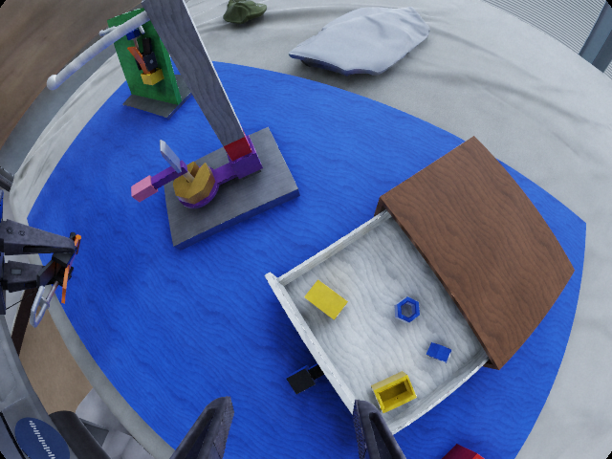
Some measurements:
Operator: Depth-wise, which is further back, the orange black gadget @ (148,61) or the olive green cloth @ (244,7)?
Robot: The olive green cloth.
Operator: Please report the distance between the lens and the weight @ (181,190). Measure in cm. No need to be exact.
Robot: 25cm.
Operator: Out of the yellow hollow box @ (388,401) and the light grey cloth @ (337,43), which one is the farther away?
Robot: The light grey cloth.
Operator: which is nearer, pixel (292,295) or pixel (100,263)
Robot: Pixel (292,295).
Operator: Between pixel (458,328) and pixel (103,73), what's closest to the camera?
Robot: Pixel (458,328).
